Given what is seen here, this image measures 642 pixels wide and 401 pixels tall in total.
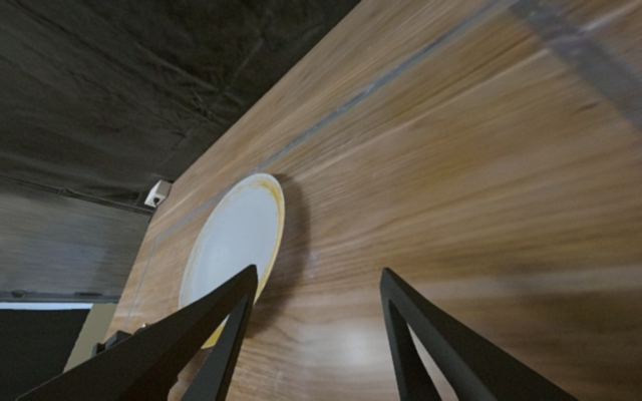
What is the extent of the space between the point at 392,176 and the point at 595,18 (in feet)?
0.60

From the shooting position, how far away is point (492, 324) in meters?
0.13

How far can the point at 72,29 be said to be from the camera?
1.412 ft

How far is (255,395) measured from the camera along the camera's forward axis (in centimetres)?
23.3

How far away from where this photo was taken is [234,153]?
557mm

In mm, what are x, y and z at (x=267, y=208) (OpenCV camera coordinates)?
(-83, 12, 323)

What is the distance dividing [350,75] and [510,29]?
0.643ft

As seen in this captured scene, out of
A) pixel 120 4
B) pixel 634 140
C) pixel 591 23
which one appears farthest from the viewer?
pixel 120 4

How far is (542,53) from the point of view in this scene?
6.72 inches

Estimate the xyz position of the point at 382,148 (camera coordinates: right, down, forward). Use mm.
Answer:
(71, -60, 241)

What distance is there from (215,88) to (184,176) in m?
0.44

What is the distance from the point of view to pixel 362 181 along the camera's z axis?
0.798 ft

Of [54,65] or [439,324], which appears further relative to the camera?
[54,65]

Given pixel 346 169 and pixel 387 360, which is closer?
pixel 387 360

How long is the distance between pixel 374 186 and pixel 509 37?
0.18 meters

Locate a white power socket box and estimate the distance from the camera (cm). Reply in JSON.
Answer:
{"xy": [162, 190], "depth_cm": 88.5}

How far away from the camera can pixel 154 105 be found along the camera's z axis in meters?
0.58

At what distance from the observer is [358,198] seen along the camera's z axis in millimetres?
238
